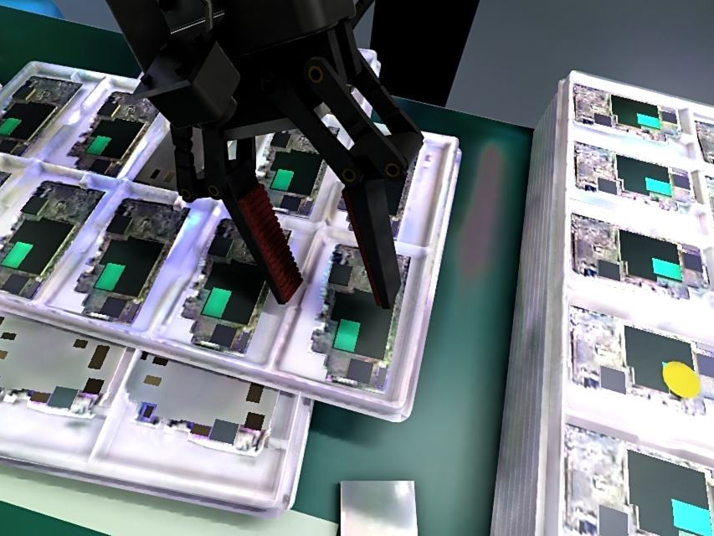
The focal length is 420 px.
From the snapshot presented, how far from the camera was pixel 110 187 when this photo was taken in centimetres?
32.2

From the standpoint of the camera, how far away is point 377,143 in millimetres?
166

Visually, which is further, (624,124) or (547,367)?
(624,124)

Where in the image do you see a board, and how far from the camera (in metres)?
(204, 399), 0.254 metres

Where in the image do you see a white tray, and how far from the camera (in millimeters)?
(238, 476), 236 millimeters

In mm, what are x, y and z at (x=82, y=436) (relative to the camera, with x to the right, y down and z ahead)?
(-162, 100, 245)

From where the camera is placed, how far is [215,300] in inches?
10.72

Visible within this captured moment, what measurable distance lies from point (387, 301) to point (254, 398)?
0.344 feet

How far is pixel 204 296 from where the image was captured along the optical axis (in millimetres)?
275

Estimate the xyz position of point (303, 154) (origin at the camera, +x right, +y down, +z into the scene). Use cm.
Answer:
(-4.3, -9.1, 33.7)

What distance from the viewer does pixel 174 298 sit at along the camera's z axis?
0.27 metres

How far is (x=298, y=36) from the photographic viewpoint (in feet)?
0.48

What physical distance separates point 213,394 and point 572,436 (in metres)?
0.21

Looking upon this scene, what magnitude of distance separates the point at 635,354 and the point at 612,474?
0.248 feet

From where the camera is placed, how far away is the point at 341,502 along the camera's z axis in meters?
0.27

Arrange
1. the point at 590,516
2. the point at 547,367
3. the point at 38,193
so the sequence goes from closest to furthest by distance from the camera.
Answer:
the point at 590,516 → the point at 547,367 → the point at 38,193

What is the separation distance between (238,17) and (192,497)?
0.792ft

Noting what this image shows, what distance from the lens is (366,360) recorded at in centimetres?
25.6

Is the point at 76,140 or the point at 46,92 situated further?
the point at 46,92
